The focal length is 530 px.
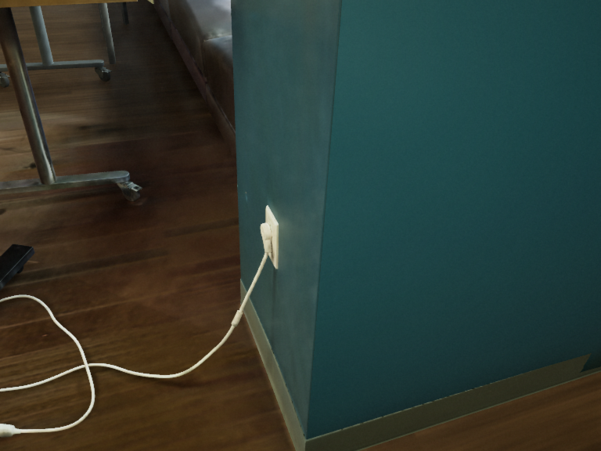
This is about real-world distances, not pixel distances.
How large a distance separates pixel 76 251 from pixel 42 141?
38.7 centimetres

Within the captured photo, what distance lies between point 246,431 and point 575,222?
0.835 meters

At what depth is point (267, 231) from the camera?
1.075 m

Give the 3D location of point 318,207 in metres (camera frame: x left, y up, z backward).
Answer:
(-0.026, 0.027, -0.796)

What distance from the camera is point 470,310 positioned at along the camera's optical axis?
1.049 metres

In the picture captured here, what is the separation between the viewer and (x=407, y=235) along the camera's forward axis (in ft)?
2.831

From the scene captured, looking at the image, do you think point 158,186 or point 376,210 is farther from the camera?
point 158,186

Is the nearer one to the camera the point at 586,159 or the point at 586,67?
the point at 586,67

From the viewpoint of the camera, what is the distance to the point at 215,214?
192.9 centimetres

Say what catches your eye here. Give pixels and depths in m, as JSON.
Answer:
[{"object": "white power cord", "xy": [267, 244], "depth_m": 1.087}]

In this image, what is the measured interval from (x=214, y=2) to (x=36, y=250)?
1.455 metres

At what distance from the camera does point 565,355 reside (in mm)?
1299

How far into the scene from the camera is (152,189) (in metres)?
2.051

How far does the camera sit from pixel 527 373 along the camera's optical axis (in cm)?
128.5

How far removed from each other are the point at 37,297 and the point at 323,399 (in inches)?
38.09

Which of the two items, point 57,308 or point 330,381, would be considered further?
point 57,308

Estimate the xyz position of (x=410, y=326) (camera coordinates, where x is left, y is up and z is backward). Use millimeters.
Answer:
(-208, -192, -1011)

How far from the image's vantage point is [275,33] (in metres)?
0.859
